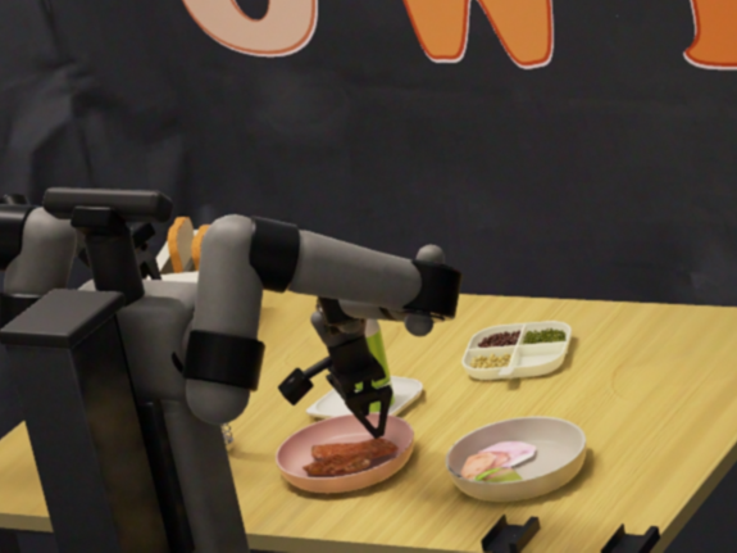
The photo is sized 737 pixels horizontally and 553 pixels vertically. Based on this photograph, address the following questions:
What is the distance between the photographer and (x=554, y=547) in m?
3.955

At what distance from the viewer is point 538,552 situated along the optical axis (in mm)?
3950

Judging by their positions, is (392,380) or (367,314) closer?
(367,314)

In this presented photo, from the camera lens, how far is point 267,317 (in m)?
4.834

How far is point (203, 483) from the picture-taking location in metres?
3.838

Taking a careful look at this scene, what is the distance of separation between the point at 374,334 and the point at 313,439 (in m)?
0.177

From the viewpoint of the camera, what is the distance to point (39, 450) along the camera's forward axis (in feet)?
12.266

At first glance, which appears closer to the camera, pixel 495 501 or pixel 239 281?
pixel 239 281

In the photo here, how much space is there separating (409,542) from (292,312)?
33.97 inches

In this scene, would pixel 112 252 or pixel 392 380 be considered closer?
pixel 112 252

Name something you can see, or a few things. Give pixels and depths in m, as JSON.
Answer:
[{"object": "pale pink food slice", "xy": [523, 450], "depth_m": 4.205}, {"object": "white divided tray", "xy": [544, 358], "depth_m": 4.488}, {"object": "bowl", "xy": [553, 435], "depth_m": 4.226}]

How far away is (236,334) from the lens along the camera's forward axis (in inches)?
146.27

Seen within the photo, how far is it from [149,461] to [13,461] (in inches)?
29.65

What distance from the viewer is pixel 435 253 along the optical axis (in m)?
3.847

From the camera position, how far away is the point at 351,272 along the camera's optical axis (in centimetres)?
376.8

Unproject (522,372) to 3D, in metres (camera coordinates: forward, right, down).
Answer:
(4.436, 0.227, 0.142)

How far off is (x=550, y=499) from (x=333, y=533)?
299 millimetres

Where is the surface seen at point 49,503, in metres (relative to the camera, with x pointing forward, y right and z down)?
(3.770, -0.399, 0.284)
